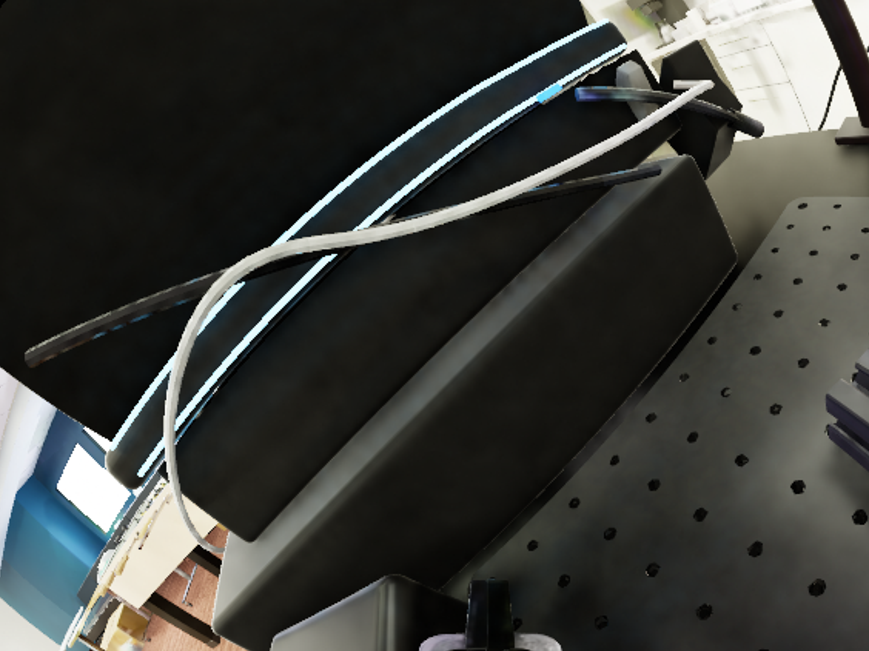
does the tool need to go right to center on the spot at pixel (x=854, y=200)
yes
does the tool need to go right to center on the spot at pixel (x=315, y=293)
no
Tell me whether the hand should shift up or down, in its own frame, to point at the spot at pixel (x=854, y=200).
Move the gripper up.
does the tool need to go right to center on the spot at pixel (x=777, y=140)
yes
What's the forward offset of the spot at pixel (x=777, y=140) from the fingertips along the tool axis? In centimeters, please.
The spot at pixel (x=777, y=140) is 19.0 centimeters ahead.
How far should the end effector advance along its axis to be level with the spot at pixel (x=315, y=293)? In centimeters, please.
Approx. 5.2 centimeters.
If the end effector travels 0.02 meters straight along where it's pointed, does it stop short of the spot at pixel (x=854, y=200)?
yes
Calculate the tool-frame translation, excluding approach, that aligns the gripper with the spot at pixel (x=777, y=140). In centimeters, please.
Shift 28.1 centimeters right and 29.5 centimeters up.
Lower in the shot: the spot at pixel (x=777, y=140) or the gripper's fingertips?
The gripper's fingertips are lower in the shot.
